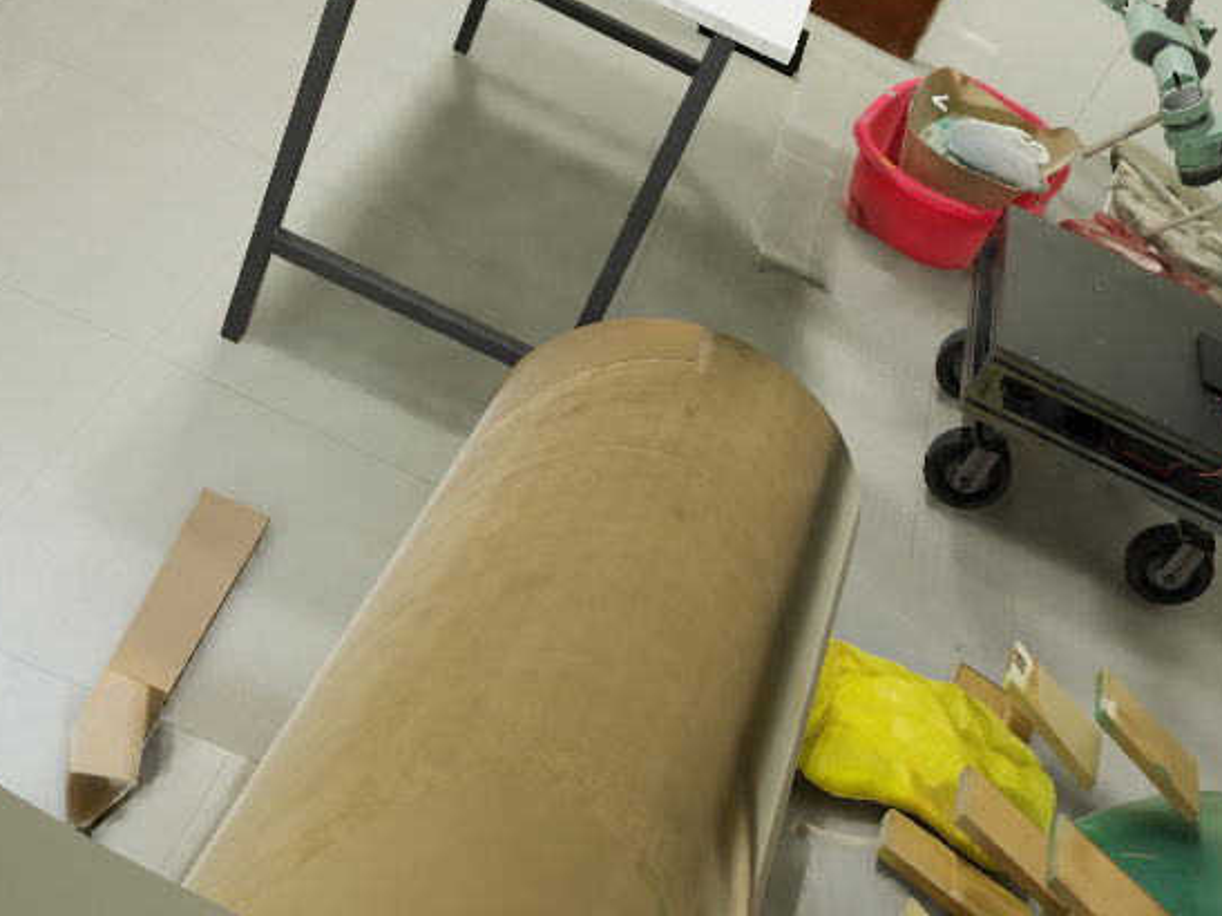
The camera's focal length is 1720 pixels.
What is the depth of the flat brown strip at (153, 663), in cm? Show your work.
Physical size ≈ 8.1 cm
Edges: (118, 646), (180, 677)
Apparent size = √((180 - 118)² + (677 - 646)²) = 69 px
Distance = focal length · physical size / apparent size = 1720 · 8.1 / 69 = 201.9 cm
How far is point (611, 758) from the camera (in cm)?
151.9
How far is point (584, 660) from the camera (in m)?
1.597
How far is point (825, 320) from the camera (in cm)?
330.0
